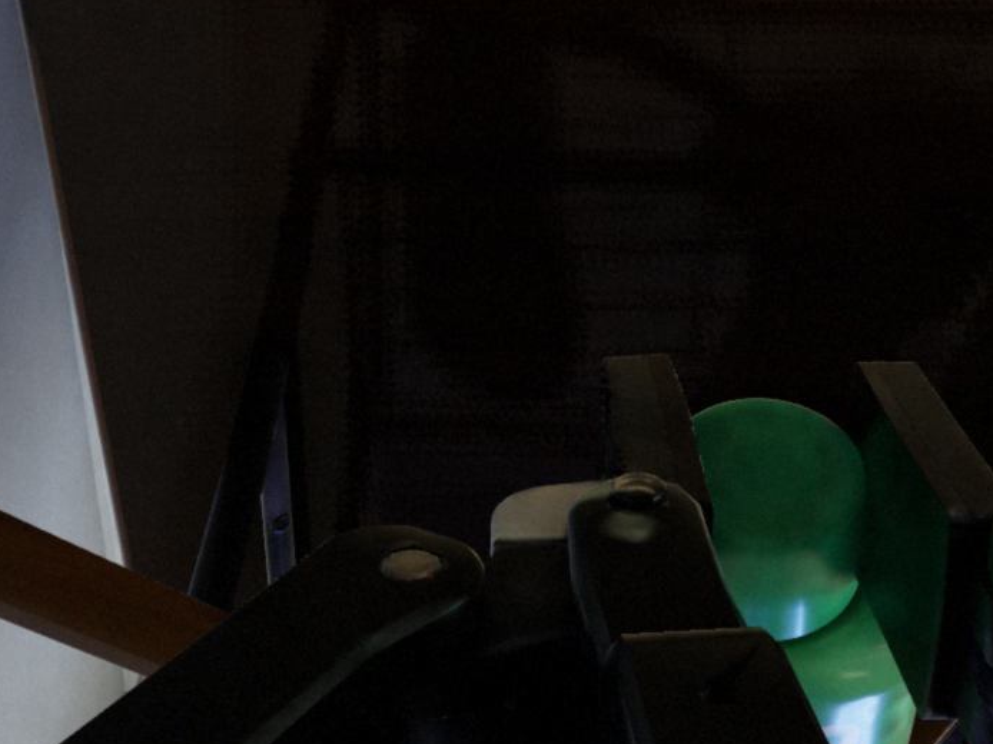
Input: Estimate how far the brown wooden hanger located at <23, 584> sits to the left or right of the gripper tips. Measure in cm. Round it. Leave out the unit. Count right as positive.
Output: -13
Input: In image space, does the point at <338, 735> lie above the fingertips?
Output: no
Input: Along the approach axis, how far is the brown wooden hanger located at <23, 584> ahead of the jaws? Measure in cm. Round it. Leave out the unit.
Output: 15
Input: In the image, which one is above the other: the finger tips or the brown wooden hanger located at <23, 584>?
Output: the finger tips
